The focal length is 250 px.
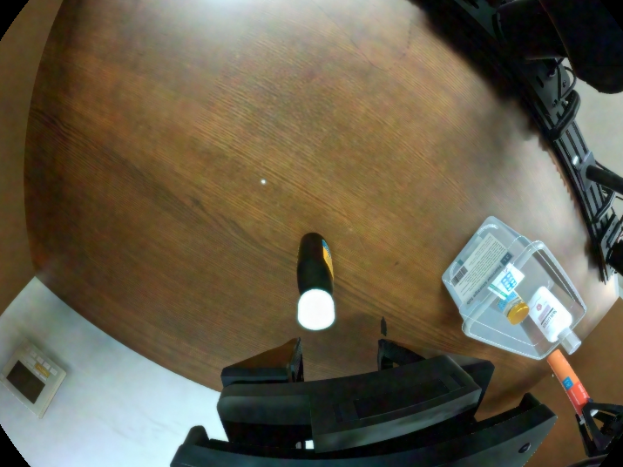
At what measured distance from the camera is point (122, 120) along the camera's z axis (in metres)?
0.222

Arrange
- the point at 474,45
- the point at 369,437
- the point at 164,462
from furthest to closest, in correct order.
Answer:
1. the point at 164,462
2. the point at 474,45
3. the point at 369,437

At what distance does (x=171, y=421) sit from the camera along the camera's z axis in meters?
0.352

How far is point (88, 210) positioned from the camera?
27.3 centimetres

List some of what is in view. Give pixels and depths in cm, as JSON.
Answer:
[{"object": "dark bottle", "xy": [310, 254], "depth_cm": 23.7}, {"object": "white bottle", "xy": [540, 313], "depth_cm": 30.8}, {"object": "orange tube", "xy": [559, 361], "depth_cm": 21.8}]

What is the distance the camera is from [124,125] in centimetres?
22.5

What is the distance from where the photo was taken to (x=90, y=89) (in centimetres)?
19.8

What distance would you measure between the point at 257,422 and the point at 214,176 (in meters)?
0.249

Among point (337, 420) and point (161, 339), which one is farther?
point (161, 339)

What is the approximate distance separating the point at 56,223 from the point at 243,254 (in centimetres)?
36.6

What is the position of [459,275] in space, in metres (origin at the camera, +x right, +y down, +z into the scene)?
(0.184, 0.053, 0.276)

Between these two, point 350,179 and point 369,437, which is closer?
point 369,437

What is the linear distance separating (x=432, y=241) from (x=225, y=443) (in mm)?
304

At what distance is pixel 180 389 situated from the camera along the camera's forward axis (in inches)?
16.69

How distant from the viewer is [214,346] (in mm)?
388

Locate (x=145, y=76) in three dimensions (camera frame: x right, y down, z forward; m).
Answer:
(-0.185, -0.174, 0.202)

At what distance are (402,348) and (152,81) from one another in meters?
0.324

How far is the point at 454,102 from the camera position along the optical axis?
216 millimetres
